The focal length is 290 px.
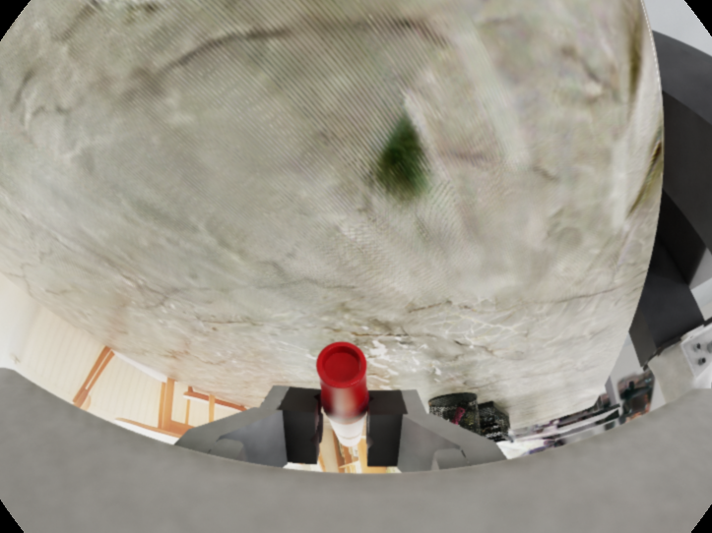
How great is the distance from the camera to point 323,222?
0.494 feet

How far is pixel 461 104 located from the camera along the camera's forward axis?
98mm

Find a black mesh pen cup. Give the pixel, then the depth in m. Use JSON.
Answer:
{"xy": [446, 396], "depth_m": 0.398}

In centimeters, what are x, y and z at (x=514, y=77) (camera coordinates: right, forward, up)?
(6.1, 8.5, 7.4)

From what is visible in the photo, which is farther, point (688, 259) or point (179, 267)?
point (688, 259)

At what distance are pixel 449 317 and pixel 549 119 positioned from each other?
0.162 m

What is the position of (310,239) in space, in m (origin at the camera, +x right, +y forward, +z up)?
(-0.025, 0.160, 0.015)

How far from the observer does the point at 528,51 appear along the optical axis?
0.247ft

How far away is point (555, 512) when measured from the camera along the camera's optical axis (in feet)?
0.064

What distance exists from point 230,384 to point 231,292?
290mm

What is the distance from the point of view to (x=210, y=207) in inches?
5.65

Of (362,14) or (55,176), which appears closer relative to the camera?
(362,14)

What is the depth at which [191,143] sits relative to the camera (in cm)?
11.3

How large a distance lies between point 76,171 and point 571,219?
30.1cm

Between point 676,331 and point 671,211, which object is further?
point 671,211

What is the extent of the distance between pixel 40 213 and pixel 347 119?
26.3 centimetres

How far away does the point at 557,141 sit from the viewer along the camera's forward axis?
0.102 meters

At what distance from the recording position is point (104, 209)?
0.142m
